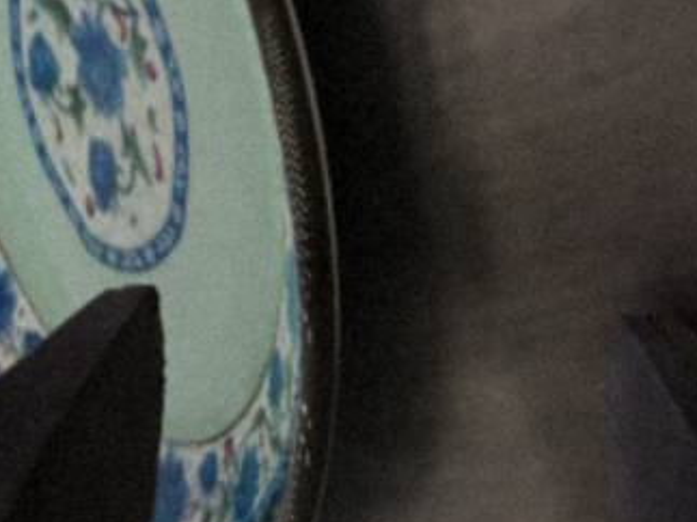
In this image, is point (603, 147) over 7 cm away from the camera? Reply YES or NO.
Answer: YES
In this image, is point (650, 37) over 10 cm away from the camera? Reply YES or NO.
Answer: YES
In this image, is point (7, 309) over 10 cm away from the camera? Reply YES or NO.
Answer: YES
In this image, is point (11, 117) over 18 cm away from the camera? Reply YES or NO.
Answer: YES
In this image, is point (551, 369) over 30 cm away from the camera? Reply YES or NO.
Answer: NO
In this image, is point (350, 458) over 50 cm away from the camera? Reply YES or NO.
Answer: NO
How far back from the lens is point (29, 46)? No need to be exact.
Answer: 25 cm
